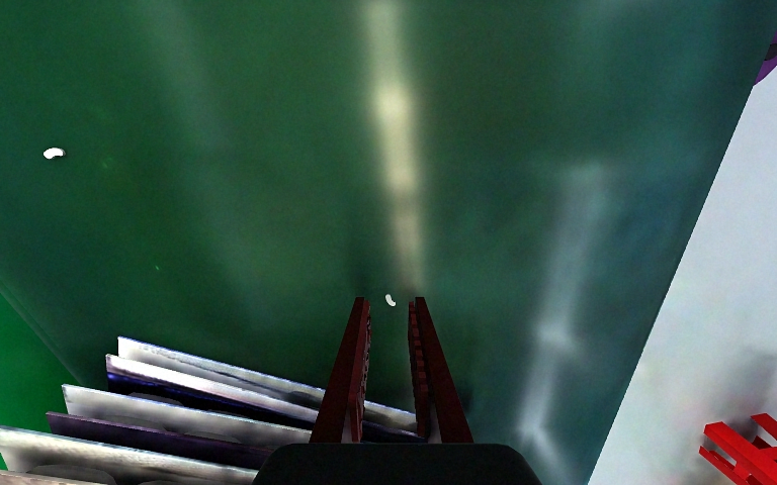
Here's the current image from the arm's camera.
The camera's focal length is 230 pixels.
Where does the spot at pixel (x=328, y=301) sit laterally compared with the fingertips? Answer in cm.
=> 3 centimeters to the left
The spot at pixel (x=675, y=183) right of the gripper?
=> Yes
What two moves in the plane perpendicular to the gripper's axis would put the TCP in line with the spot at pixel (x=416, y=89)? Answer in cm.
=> 1 centimeter to the right, then 9 centimeters up
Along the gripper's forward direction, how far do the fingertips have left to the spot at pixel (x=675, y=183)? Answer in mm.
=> 19 millimeters
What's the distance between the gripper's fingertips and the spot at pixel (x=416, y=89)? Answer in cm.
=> 10 centimeters
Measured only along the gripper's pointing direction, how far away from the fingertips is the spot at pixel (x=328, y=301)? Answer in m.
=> 0.02 meters
